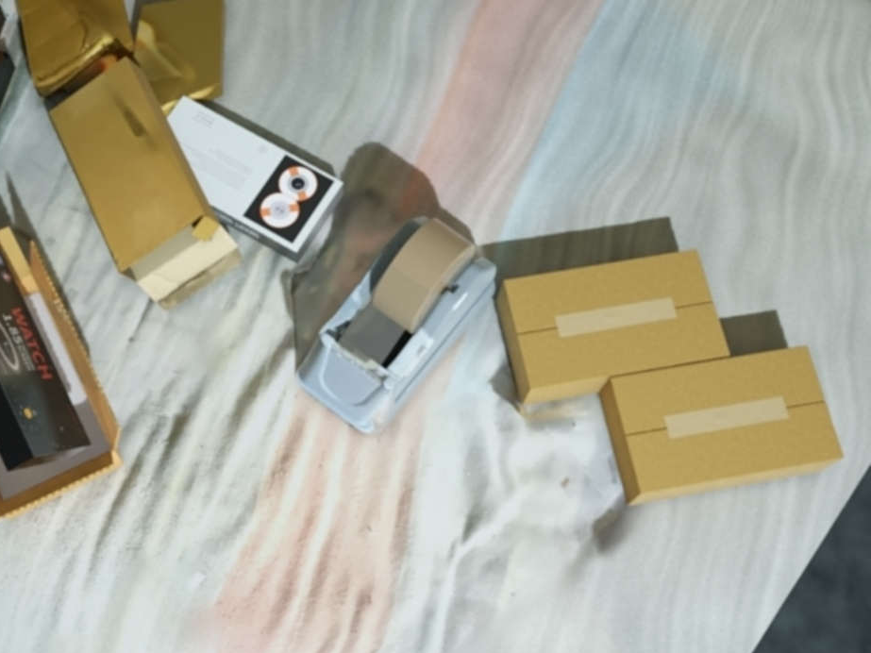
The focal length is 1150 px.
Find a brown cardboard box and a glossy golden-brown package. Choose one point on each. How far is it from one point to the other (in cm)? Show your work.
Brown cardboard box: at (622, 309), depth: about 113.6 cm
Glossy golden-brown package: at (62, 48), depth: about 123.4 cm
Difference across the image: about 64.7 cm
Depth difference = 123.4 - 113.6 = 9.8 cm
Straight-line distance = sqrt(difference across the image^2 + depth difference^2) = sqrt(64.7^2 + 9.8^2) = 65.4 cm
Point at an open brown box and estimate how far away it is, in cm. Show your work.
Position in the image: (166, 193)
Opposite edges: (84, 85), (196, 292)
Span in the image = sqrt((196 - 84)^2 + (292 - 85)^2) = 235 px
Actual span: about 25.0 cm
Depth = focal length * actual span / span in the image = 1150 * 25.0 / 235 = 122.3 cm
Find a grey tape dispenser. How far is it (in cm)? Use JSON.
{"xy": [349, 384], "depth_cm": 110.2}
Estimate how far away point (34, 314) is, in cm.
114.2
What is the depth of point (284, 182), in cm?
119.7
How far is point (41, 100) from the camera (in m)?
1.244
